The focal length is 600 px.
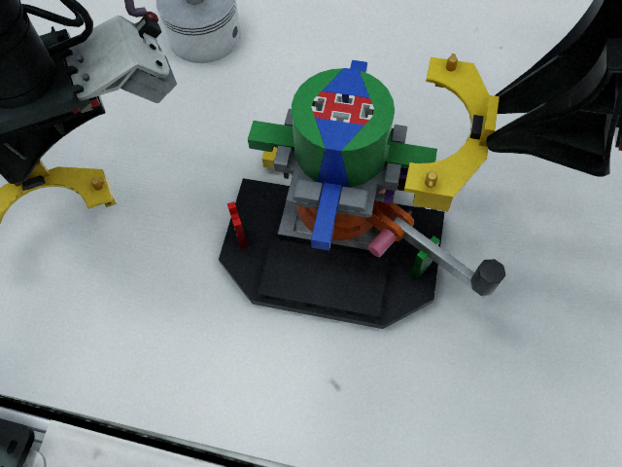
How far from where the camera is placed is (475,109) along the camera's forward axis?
1.455ft

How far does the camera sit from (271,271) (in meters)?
0.539

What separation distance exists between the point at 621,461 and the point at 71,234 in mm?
527

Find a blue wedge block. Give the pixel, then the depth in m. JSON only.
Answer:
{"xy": [340, 138], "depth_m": 0.429}

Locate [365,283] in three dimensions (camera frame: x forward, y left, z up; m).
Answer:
(0.532, -0.049, -0.045)

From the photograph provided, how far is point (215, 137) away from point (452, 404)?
354 mm

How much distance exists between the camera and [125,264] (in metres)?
0.569

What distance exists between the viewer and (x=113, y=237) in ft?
1.908

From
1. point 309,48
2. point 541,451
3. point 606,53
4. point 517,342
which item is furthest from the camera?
point 309,48

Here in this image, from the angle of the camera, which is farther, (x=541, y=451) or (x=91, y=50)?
(x=541, y=451)

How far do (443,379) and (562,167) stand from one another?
255 mm

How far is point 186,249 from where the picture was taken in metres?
0.574

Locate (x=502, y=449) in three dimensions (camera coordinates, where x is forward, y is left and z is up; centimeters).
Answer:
(48.6, -15.6, -17.6)

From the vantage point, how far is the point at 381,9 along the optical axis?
0.709 m

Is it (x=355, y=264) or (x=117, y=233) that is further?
(x=117, y=233)

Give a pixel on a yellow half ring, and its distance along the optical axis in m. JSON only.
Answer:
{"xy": [459, 76], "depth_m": 0.458}

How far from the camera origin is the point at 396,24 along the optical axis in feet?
2.287

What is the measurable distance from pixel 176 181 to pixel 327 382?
0.834 feet

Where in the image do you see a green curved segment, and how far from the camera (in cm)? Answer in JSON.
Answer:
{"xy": [374, 152], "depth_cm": 44.0}

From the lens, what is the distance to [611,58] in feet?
1.021
